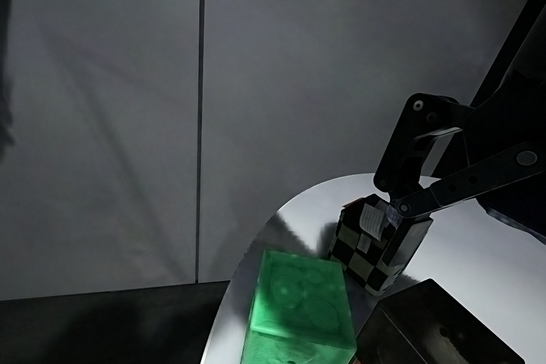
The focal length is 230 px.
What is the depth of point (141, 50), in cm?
57.6
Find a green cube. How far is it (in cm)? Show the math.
Pixel: (305, 306)
Edge pixels: (251, 312), (354, 333)
Apparent size = √((354 − 251)² + (333 − 312)²) = 105 px
Actual size ≈ 5.4 cm
Distance from the camera = focal length × actual size ÷ apparent size = 230 × 5.4 ÷ 105 = 11.8 cm
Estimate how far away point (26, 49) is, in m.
0.528
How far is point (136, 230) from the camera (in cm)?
82.8
